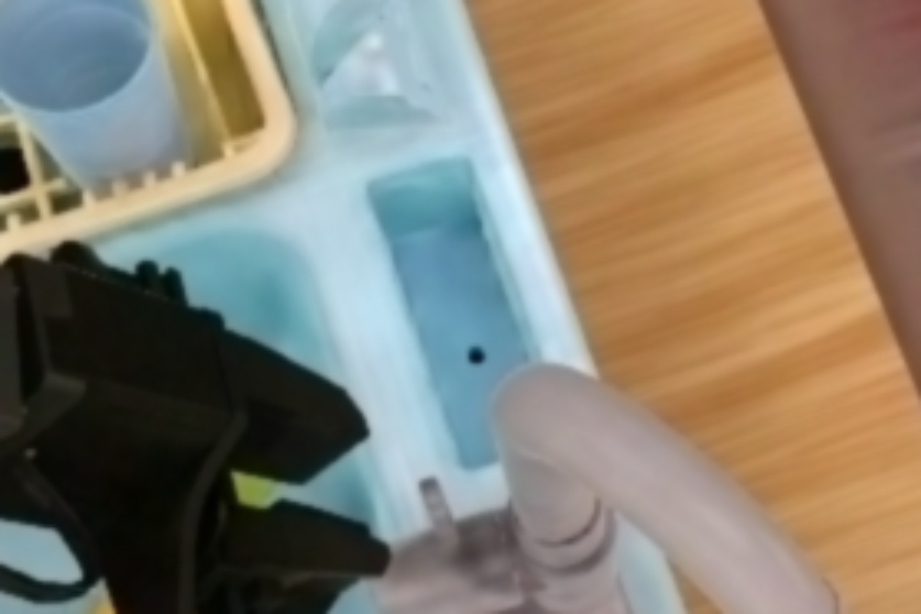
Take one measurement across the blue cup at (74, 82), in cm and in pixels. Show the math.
True span ≈ 4.4 cm
Edges: (7, 105), (164, 53)
Span in pixels = √((164 − 7)² + (105 − 53)²) = 165 px
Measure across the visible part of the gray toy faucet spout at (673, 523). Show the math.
True span ≈ 7.9 cm
Edges: (492, 431), (844, 610)
Span in pixels = √((844 − 492)² + (610 − 431)²) = 395 px
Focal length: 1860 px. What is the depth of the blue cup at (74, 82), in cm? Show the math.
Depth = focal length × true span ÷ span in pixels = 1860 × 4.4 ÷ 165 = 49.6 cm
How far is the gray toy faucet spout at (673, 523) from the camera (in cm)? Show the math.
Depth = focal length × true span ÷ span in pixels = 1860 × 7.9 ÷ 395 = 37.2 cm
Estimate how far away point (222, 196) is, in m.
0.54
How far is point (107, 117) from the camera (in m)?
0.51
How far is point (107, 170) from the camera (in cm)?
53.4
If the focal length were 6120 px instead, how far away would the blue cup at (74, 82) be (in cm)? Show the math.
Depth = focal length × true span ÷ span in pixels = 6120 × 4.4 ÷ 165 = 163.2 cm
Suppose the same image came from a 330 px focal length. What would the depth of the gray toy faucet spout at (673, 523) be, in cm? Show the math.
Depth = focal length × true span ÷ span in pixels = 330 × 7.9 ÷ 395 = 6.6 cm
